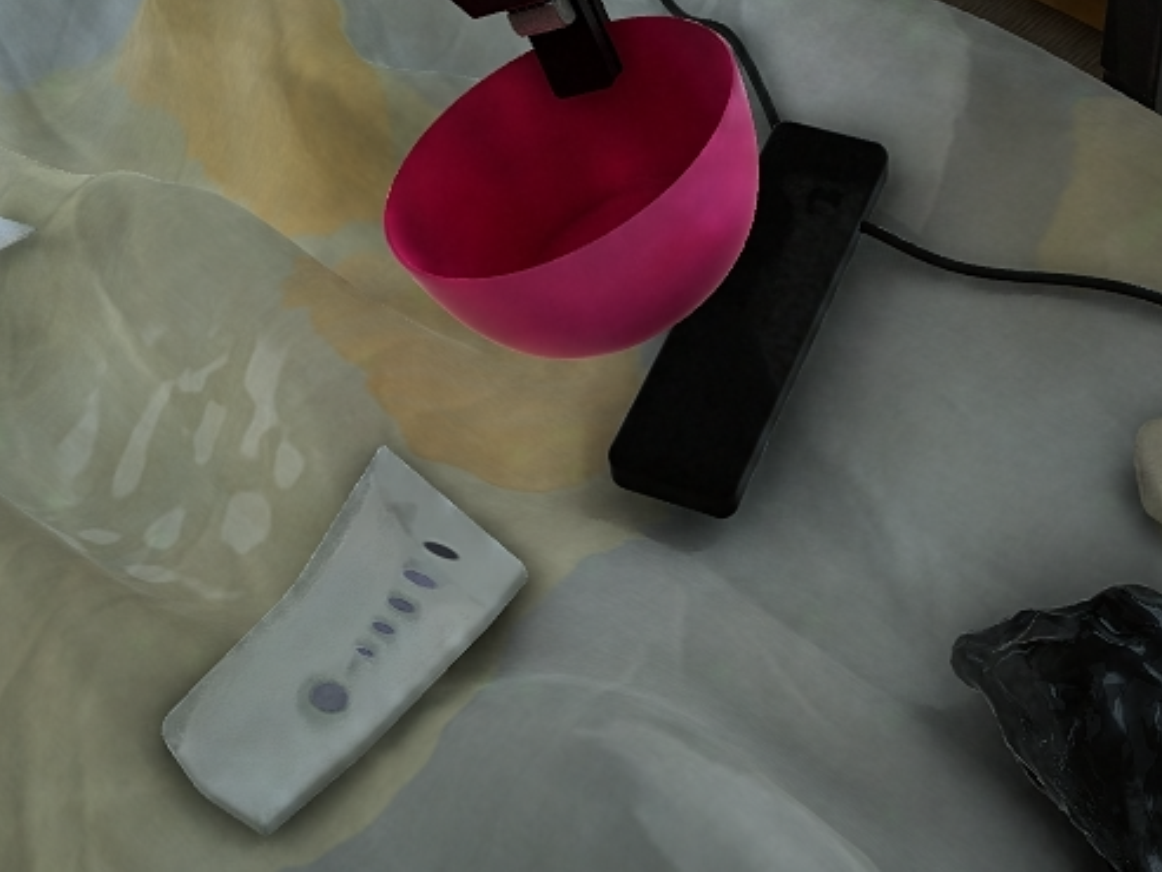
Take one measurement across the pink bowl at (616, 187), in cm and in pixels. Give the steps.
Actual size ≈ 11.6 cm
Edge pixels: (403, 267), (753, 132)
Size in pixels = √((753 − 403)² + (267 − 132)²) = 375 px
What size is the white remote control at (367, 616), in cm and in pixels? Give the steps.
Actual size ≈ 11.9 cm
Edge pixels: (212, 803), (458, 509)
Size in pixels = √((458 − 212)² + (803 − 509)²) = 383 px
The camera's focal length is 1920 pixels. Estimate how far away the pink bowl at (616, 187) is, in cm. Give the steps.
Distance from the camera = focal length × actual size ÷ size in pixels = 1920 × 11.6 ÷ 375 = 59.4 cm
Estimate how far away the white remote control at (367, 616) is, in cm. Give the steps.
Distance from the camera = focal length × actual size ÷ size in pixels = 1920 × 11.9 ÷ 383 = 59.7 cm
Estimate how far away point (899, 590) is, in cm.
60.3
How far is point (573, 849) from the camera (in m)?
0.492
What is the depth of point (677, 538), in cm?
63.4
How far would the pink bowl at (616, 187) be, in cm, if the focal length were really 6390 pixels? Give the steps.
Distance from the camera = focal length × actual size ÷ size in pixels = 6390 × 11.6 ÷ 375 = 197.7 cm
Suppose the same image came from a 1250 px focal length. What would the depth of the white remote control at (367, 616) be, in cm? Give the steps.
Distance from the camera = focal length × actual size ÷ size in pixels = 1250 × 11.9 ÷ 383 = 38.8 cm
